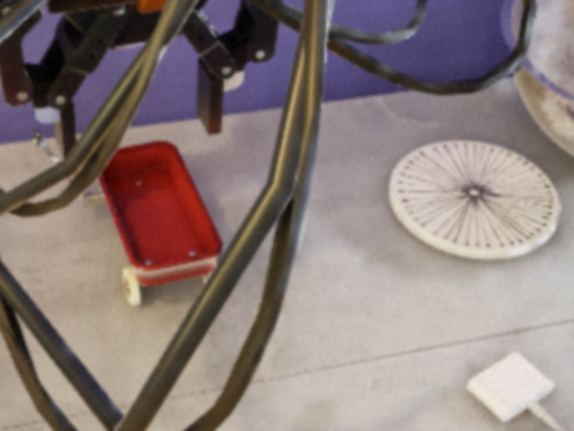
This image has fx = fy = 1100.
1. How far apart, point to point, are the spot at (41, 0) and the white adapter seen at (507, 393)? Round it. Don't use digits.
thirty-two centimetres
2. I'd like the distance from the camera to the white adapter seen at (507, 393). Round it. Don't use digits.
fifty-six centimetres
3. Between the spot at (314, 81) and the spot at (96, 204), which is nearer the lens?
the spot at (314, 81)
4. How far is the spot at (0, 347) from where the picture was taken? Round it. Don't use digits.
fifty-seven centimetres
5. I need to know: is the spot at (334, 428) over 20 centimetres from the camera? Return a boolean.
true
